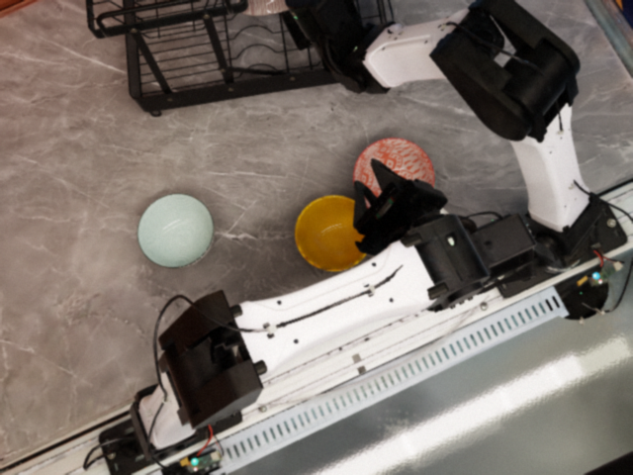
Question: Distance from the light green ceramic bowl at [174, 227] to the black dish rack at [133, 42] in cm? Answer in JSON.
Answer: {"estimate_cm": 31.4}

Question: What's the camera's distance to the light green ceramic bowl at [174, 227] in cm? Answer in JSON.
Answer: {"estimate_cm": 102.6}

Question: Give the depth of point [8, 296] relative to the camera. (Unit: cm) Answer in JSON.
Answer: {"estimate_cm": 104.0}

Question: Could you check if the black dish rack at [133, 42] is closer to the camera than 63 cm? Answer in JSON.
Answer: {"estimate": false}

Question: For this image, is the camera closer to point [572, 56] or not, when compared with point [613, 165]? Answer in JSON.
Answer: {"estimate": true}

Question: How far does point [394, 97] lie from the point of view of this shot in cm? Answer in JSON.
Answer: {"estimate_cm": 106.7}

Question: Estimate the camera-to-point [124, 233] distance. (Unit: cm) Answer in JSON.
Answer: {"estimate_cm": 104.7}

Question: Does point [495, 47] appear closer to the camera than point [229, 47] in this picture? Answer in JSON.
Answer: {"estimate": true}

